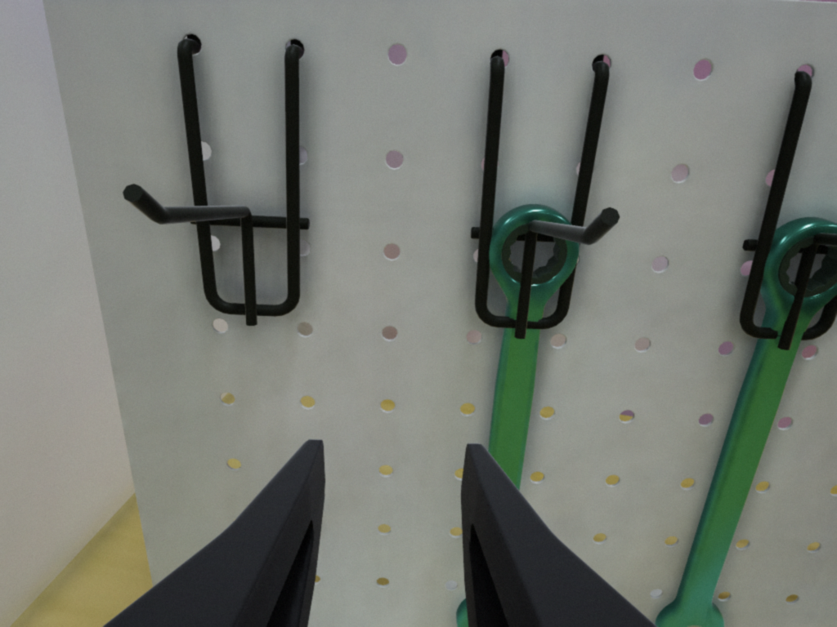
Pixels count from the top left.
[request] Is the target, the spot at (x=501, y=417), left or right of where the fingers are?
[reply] right
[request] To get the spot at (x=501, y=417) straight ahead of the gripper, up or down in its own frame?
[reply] down
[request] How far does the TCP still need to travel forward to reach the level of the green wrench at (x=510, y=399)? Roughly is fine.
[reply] 5 cm
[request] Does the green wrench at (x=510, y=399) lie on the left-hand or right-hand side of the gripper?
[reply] right
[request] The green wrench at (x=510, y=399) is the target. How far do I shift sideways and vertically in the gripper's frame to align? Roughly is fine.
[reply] 3 cm right and 3 cm down
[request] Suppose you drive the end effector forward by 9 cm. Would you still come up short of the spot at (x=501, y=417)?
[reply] no
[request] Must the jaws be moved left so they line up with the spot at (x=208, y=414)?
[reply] yes
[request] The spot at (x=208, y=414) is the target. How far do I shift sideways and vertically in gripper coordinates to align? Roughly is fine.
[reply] 6 cm left and 4 cm down
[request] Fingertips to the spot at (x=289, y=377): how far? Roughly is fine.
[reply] 8 cm
